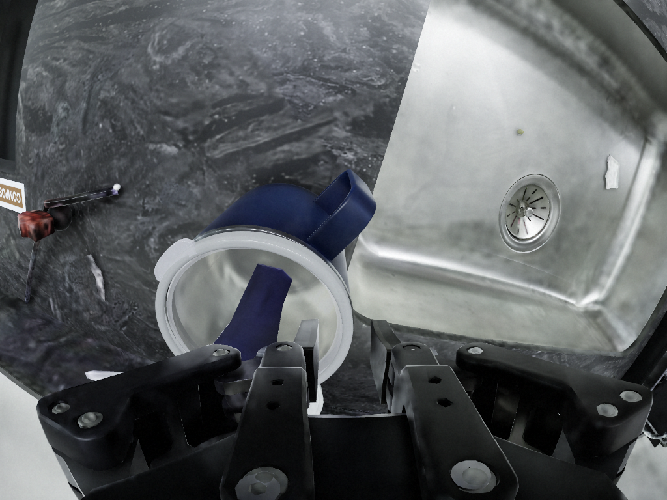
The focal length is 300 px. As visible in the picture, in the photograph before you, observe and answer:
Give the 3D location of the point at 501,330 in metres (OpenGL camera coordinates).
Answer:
(0.197, -0.095, -0.308)

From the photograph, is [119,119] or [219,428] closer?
[219,428]

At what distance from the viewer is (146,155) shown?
0.620 ft

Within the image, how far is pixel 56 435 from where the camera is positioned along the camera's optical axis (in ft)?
0.101

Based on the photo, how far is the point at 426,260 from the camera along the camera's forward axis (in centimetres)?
38.9

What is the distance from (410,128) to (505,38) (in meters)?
0.188

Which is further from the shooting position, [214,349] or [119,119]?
[119,119]

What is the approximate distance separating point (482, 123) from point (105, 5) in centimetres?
41.4

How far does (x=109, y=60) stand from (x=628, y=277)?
756 millimetres

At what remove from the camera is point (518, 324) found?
1.067 feet

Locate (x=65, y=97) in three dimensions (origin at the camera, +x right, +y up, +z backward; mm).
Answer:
(-229, 130, -161)

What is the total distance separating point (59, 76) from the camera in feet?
0.499

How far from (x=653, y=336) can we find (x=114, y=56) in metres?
0.788

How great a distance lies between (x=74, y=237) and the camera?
8.41 inches

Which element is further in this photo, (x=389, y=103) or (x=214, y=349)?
(x=389, y=103)

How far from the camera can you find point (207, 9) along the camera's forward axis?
148 mm

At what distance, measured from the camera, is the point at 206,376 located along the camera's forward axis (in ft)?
0.226
